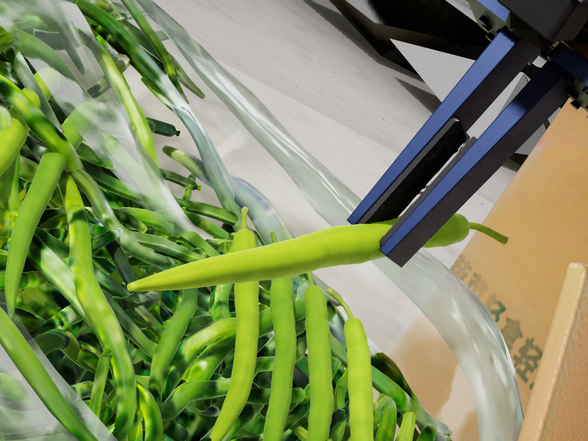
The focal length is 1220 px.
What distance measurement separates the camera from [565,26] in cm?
38.7

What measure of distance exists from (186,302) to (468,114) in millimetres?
255

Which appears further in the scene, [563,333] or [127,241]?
[127,241]

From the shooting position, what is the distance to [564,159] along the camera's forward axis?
1.100m

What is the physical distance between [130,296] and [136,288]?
29.0 centimetres

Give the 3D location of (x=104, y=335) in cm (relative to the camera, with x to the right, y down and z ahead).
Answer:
(-8.3, 5.0, 53.3)

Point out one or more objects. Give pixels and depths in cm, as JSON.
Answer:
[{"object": "long green pepper", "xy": [364, 421], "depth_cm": 65.7}, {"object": "pale green pepper", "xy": [329, 254], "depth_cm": 39.8}]

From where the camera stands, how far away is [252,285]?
2.180ft

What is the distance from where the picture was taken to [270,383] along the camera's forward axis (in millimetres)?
725

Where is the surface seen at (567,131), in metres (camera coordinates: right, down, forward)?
(0.249, -0.081, 1.111)

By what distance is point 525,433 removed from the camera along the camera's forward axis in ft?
0.698

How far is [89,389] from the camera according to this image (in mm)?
533

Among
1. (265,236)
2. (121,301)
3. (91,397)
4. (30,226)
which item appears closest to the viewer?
(91,397)

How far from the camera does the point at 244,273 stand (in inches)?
14.13

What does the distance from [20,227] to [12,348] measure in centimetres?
8.7

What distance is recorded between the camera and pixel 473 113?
1.446 feet

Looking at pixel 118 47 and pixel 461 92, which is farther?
pixel 118 47

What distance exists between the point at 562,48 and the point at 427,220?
0.074 m
